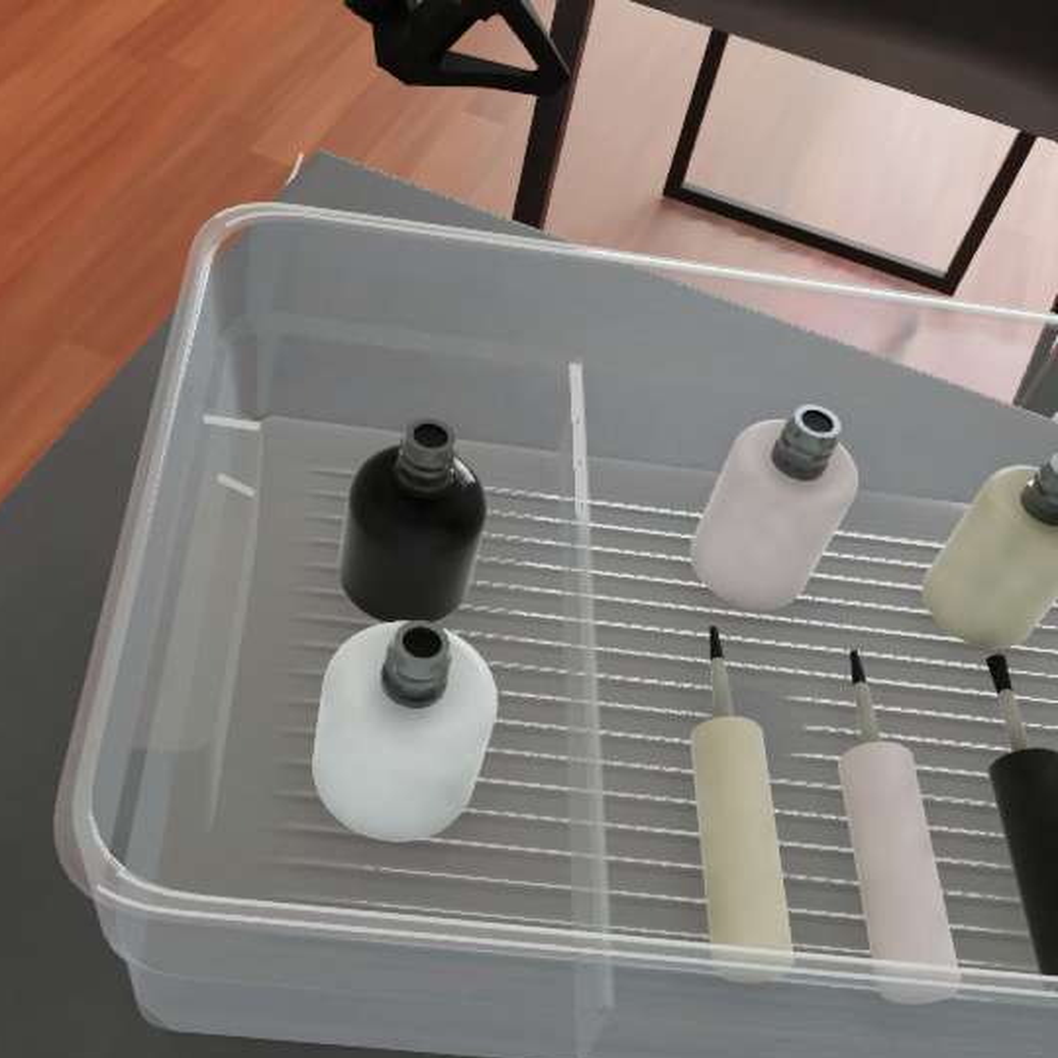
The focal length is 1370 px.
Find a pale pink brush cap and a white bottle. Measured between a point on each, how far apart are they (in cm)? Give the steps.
Pale pink brush cap: at (884, 870), depth ≈ 28.2 cm
White bottle: at (389, 709), depth ≈ 26.4 cm
Difference across the image ≈ 10.7 cm
Depth difference = 28.2 − 26.4 = 1.8 cm
Distance = √(difference across the image² + depth difference²) = √(10.7² + 1.8²) = 10.9 cm
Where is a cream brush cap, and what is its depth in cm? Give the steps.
Pixel: (723, 776)
Edges: (696, 795), (769, 786)
Apparent size = √((769 − 696)² + (795 − 786)²) = 74 px
Real size ≈ 1.5 cm
Depth = focal length × real size ÷ apparent size = 1370 × 1.5 ÷ 74 = 27.8 cm
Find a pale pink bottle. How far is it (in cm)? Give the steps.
Pixel: (758, 517)
Edges: (729, 600), (825, 408)
Apparent size = √((825 − 729)² + (600 − 408)²) = 215 px
Real size ≈ 5.3 cm
Depth = focal length × real size ÷ apparent size = 1370 × 5.3 ÷ 215 = 33.8 cm
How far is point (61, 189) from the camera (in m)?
1.602
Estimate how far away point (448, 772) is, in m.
0.267
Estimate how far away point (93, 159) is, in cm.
164.6
